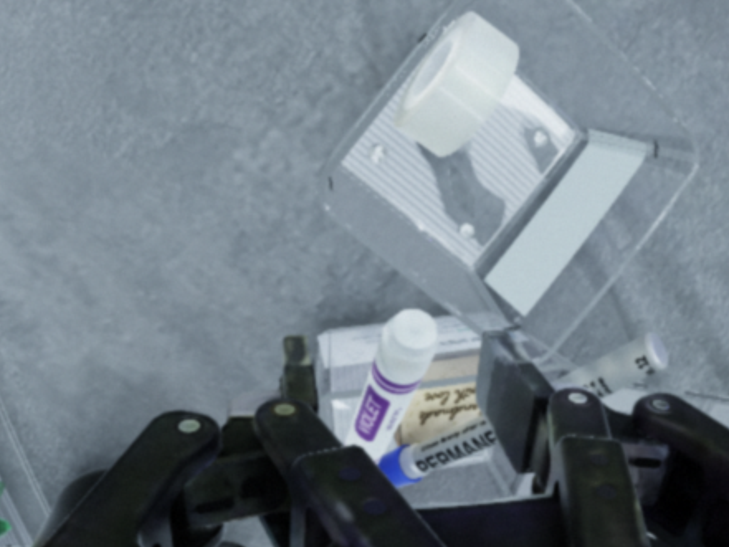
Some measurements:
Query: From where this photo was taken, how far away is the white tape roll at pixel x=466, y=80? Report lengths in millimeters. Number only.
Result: 204
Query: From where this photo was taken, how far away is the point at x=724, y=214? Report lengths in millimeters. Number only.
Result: 296
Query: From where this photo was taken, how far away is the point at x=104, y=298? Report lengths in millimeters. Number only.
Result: 266
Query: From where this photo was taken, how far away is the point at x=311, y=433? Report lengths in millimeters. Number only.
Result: 113
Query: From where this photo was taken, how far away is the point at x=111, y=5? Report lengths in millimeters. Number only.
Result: 230
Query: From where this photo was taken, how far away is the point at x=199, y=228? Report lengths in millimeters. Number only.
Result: 264
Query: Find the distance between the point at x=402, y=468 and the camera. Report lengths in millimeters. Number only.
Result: 259
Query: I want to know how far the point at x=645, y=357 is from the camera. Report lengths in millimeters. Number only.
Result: 189
